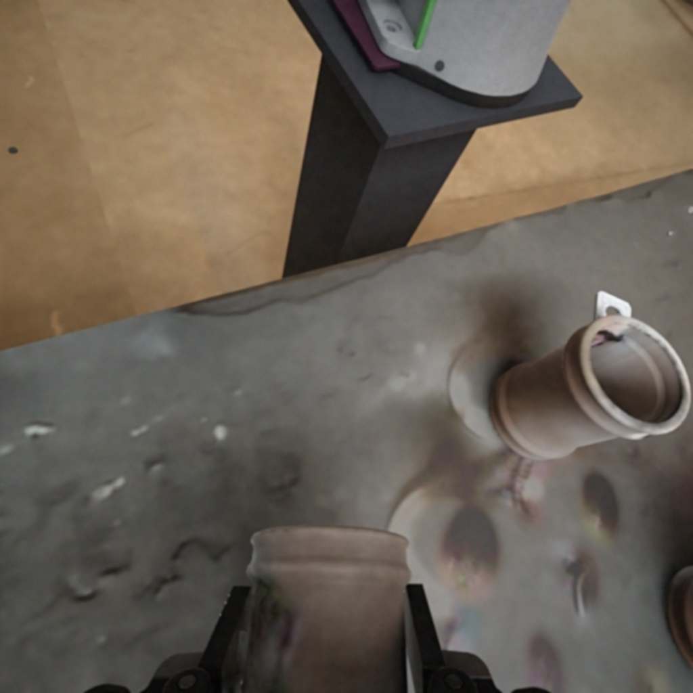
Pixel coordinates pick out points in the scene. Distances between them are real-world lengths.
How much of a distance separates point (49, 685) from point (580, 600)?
24.8 cm

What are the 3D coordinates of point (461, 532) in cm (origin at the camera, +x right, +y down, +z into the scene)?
(6.1, 9.8, 22.5)

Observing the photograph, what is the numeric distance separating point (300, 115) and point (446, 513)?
1.704 metres

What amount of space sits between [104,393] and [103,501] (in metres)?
0.051

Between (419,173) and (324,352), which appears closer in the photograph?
(324,352)

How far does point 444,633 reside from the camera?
0.670ft

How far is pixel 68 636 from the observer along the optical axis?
172mm

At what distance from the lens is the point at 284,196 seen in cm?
144.5

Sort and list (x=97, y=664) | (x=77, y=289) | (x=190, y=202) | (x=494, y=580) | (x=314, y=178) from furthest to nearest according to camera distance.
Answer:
(x=190, y=202) > (x=77, y=289) > (x=314, y=178) > (x=494, y=580) > (x=97, y=664)

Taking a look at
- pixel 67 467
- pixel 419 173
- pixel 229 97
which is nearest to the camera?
pixel 67 467

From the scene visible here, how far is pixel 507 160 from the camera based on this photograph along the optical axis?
179.2 centimetres

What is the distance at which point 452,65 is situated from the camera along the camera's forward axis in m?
0.336

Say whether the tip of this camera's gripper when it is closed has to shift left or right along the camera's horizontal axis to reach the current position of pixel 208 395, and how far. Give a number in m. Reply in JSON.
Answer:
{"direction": "left", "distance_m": 0.065}

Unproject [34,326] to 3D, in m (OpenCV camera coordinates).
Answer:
(-0.806, -0.052, 1.095)

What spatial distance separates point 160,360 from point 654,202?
0.416 meters

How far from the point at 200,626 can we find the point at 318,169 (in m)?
0.500

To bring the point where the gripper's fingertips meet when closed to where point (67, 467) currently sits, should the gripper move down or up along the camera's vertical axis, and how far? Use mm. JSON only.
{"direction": "up", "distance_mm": 41}

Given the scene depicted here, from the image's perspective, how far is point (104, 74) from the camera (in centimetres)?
147.0

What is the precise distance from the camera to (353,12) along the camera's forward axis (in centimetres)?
35.5

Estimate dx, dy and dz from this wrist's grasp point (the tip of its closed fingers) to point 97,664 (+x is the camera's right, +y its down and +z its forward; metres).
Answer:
(-0.093, 0.031, 0.012)

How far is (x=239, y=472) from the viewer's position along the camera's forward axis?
0.211m

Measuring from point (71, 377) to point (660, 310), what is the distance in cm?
39.3

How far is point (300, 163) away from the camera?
1518 millimetres

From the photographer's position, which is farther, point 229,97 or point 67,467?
point 229,97

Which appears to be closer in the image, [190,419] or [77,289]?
[190,419]

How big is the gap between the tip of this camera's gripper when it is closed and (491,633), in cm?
10.3

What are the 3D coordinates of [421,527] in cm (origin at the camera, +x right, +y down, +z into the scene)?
(3.9, 9.4, 22.1)
